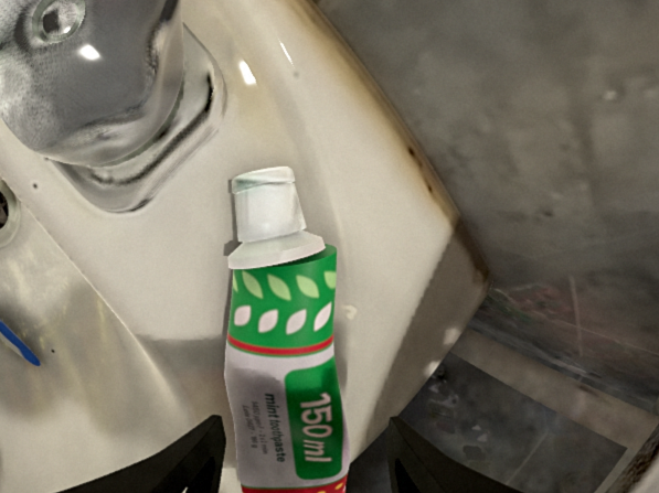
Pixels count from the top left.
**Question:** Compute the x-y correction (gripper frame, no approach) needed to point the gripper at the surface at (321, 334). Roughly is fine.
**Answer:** 1 cm to the right / 4 cm up

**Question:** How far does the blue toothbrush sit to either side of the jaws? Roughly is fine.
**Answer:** 23 cm to the left

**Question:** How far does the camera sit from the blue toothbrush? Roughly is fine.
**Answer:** 16 cm

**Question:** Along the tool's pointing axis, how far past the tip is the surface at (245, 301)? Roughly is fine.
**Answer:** 1 cm

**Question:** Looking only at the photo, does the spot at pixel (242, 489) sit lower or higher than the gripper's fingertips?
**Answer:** lower

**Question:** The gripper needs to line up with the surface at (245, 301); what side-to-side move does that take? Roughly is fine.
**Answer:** 2 cm to the left

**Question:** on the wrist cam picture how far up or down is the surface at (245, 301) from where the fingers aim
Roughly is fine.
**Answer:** 5 cm up

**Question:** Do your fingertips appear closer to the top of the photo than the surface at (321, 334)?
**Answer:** no

